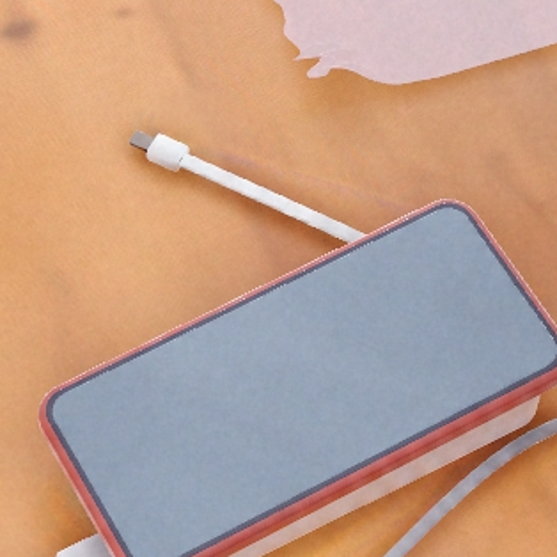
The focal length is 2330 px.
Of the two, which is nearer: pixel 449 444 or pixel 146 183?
pixel 449 444

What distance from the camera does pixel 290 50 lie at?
884 mm

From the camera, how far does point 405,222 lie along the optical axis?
2.624ft

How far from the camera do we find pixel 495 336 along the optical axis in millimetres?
779

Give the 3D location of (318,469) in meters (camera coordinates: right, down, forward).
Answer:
(0.013, 0.062, 0.754)

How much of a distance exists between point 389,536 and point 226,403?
0.246ft

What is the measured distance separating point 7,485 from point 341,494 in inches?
4.68

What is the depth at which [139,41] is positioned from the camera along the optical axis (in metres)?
0.89

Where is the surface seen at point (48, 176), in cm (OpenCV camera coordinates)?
(-8.4, -3.7, 85.5)

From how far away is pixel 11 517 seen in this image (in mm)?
788

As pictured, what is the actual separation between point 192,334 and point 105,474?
58 mm

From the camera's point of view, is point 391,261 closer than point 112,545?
No

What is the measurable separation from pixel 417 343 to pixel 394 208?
0.288 feet

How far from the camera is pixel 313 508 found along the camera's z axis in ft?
2.47

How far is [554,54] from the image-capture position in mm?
886

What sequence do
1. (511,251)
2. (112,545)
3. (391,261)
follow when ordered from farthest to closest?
(511,251) → (391,261) → (112,545)

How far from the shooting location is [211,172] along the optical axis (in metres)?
0.85
